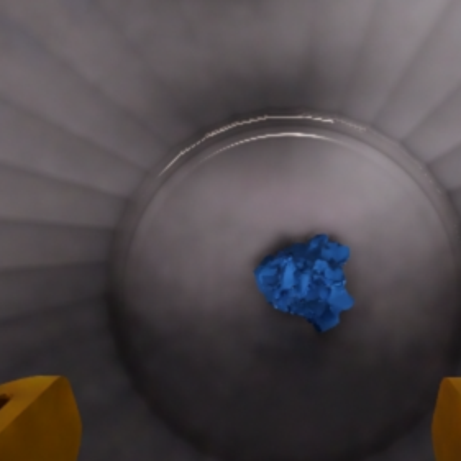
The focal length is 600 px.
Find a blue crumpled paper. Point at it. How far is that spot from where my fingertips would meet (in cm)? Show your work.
Where the fingertips would meet: pixel (251, 400), depth: about 9.7 cm
Blue crumpled paper: pixel (294, 276), depth: about 28.3 cm
Forward = object depth - fingertip depth = 28.3 - 9.7 = 18.6 cm
Right of the fingertips: about 0.9 cm
Down from the fingertips: about -3.4 cm
Total distance = sqrt(forward^2 + right^2 + down^2) = sqrt(18.6^2 + 0.9^2 + (-3.4)^2) = 18.9 cm
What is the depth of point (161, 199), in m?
0.310
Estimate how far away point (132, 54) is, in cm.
19.3
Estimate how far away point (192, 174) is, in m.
0.309
